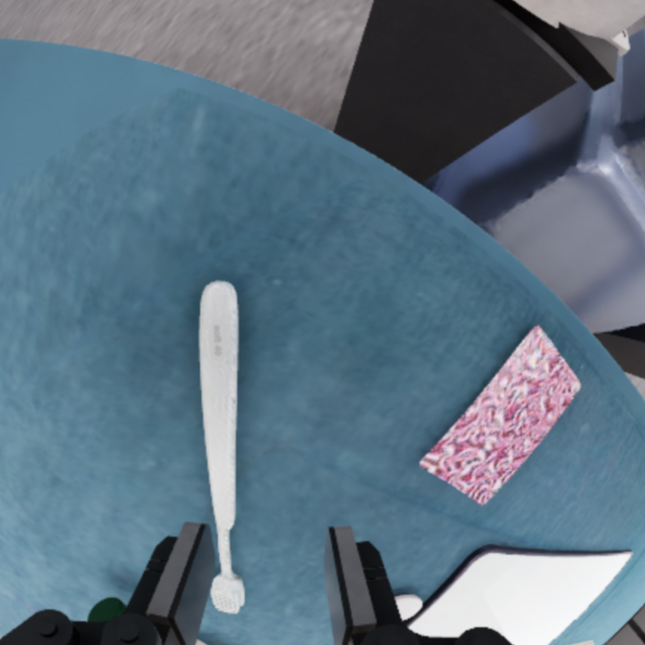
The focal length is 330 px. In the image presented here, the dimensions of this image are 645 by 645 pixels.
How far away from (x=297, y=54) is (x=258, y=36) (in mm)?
143

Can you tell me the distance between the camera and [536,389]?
0.146 m

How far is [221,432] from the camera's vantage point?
128mm

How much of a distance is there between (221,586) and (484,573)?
0.165m

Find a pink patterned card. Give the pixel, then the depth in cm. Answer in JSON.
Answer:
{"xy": [473, 460], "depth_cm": 14.8}

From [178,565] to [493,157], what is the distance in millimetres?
497

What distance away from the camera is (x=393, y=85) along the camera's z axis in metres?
0.254

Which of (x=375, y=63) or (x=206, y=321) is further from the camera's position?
(x=375, y=63)

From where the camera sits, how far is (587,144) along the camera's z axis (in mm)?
194

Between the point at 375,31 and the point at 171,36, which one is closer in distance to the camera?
the point at 375,31

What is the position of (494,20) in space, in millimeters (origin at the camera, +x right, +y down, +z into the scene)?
(113, -185, 127)

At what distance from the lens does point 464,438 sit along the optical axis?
144mm

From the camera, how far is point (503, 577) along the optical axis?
16.3cm

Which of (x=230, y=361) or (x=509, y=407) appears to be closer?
(x=230, y=361)

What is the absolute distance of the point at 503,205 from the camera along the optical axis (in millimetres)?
301

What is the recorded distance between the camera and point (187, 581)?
5.8cm

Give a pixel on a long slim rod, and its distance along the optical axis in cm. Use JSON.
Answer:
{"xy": [221, 466], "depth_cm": 13.0}

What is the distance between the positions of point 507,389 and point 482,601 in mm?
176

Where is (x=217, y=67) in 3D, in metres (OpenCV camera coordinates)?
(-0.289, -0.758, 0.750)
